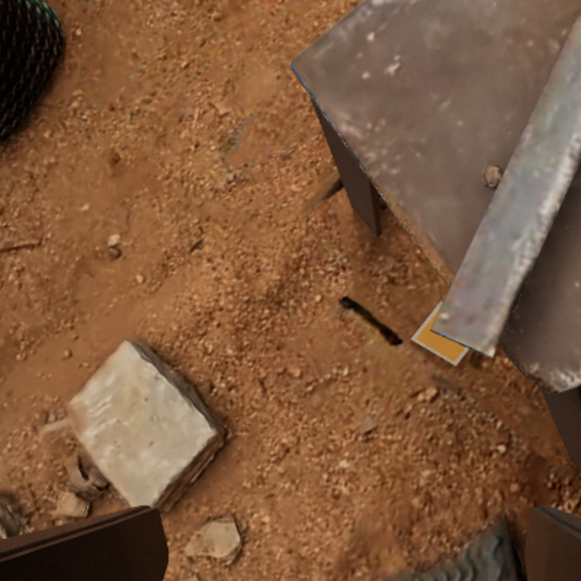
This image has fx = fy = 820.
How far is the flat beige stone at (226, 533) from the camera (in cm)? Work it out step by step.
Physical span ≈ 3.2 cm
Edge pixels: (212, 553), (235, 521)
Apparent span = √((235 − 212)² + (553 − 521)²) = 39 px
Depth = focal length × physical span ÷ apparent span = 820 × 3.2 ÷ 39 = 67.3 cm
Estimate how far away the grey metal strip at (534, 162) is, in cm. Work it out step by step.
Physical span ≈ 1.9 cm
Edge pixels: (512, 153), (572, 179)
Apparent span = √((572 − 512)² + (179 − 153)²) = 65 px
Depth = focal length × physical span ÷ apparent span = 820 × 1.9 ÷ 65 = 24.0 cm
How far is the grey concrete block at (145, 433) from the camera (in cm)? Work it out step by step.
Physical span ≈ 12.3 cm
Edge pixels: (90, 377), (191, 479)
Apparent span = √((191 − 90)² + (479 − 377)²) = 144 px
Depth = focal length × physical span ÷ apparent span = 820 × 12.3 ÷ 144 = 70.0 cm
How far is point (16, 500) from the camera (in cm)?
72.2
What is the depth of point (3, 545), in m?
0.085
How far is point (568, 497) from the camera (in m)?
0.685
